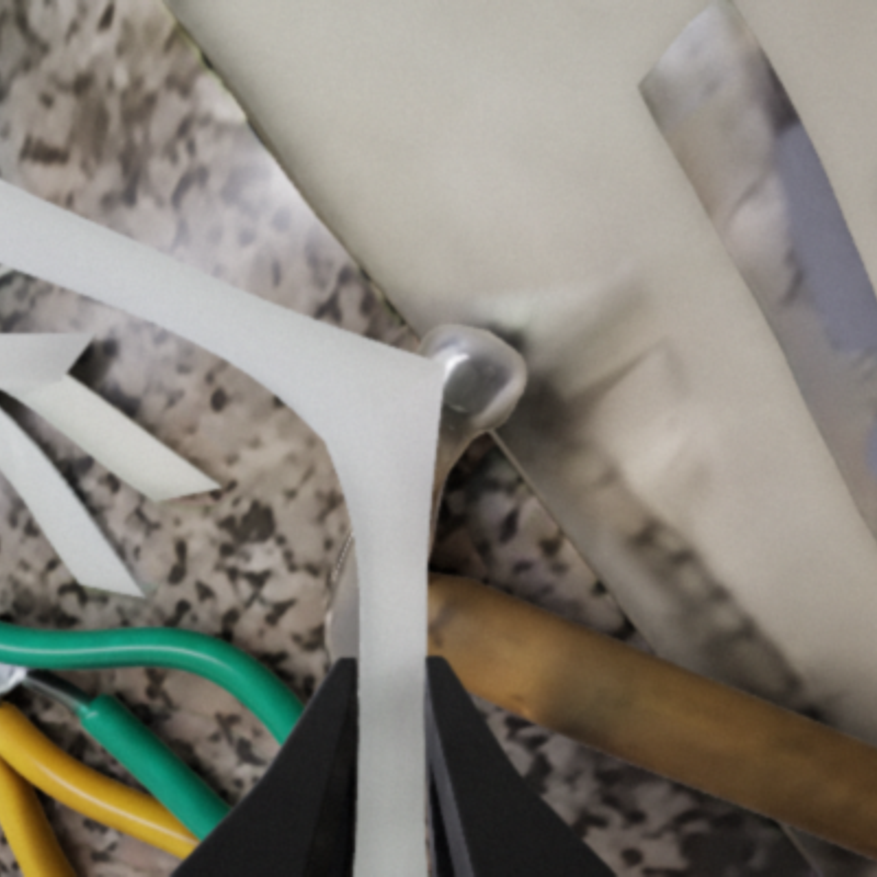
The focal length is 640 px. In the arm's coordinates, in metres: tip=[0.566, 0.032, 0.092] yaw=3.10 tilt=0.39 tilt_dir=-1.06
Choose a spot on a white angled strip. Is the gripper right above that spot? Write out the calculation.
White angled strip: at (400, 397)
Spot straight below the gripper: (402, 659)
Gap right in the picture ≈ -0.001 m
Gap up in the picture ≈ 0.046 m
Picture right, in the arm's axes = (cos(yaw), sin(yaw)) = (cos(3.10), sin(3.10)) = (-0.999, 0.042)
Picture up, in the arm's axes = (-sin(yaw), cos(yaw)) = (-0.042, -0.999)
Move = gap right × picture right + gap up × picture up = -0.001 × (-0.999, 0.042) + 0.046 × (-0.042, -0.999) = (-0.001, -0.046) m
New position = tip + move = (0.566, 0.032) + (-0.001, -0.046) = (0.565, -0.014) m
Distance to move = √((-0.001)² + (-0.046)²) = 0.046 m
Lined up (within 0.02 m)? 0.046 ≥ 0.02, so no
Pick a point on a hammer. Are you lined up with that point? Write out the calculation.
Hammer: at (623, 707)
Spot straight below the gripper: (402, 659)
Gap right in the picture ≈ 0.043 m
Gap up in the picture ≈ -0.023 m
Picture right, in the arm's axes = (cos(yaw), sin(yaw)) = (cos(3.10), sin(3.10)) = (-0.999, 0.042)
Picture up, in the arm's axes = (-sin(yaw), cos(yaw)) = (-0.042, -0.999)
Move = gap right × picture right + gap up × picture up = 0.043 × (-0.999, 0.042) + (-0.023) × (-0.042, -0.999) = (-0.042, 0.025) m
New position = tip + move = (0.566, 0.032) + (-0.042, 0.025) = (0.524, 0.057) m
Distance to move = √((-0.042)² + 0.025²) = 0.049 m
Lined up (within 0.02 m)? 0.049 ≥ 0.02, so no
